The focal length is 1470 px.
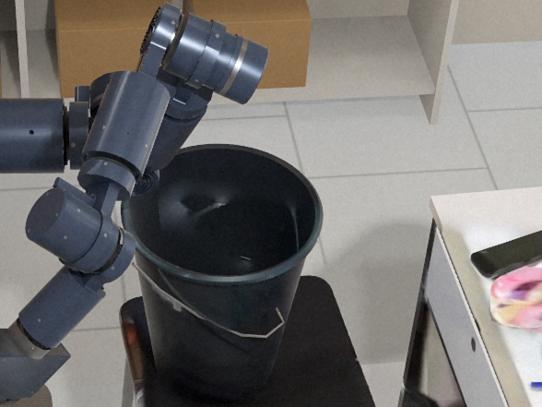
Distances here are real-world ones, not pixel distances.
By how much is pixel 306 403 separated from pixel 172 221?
363 mm

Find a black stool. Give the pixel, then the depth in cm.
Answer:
(299,383), 239.5 cm

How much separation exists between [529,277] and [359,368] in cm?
40.2

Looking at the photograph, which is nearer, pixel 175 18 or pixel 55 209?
pixel 55 209

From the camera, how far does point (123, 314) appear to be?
97.79 inches

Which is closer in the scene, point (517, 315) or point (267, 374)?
point (517, 315)

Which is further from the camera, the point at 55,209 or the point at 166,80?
the point at 166,80

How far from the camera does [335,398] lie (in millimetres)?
2376

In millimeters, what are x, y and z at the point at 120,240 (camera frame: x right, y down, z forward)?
(-165, 40, 1609)

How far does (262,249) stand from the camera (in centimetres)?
237.9

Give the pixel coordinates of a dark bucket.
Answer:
[221,239]

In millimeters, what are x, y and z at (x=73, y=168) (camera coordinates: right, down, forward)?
(-268, -47, 1996)

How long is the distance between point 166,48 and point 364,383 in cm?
88.8

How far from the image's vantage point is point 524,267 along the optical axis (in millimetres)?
2167

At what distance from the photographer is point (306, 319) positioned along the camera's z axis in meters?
2.500

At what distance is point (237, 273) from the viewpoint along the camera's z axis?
2.429m

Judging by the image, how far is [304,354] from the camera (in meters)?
2.441

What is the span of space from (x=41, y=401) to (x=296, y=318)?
54.3 centimetres

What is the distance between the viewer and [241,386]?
2.324 m
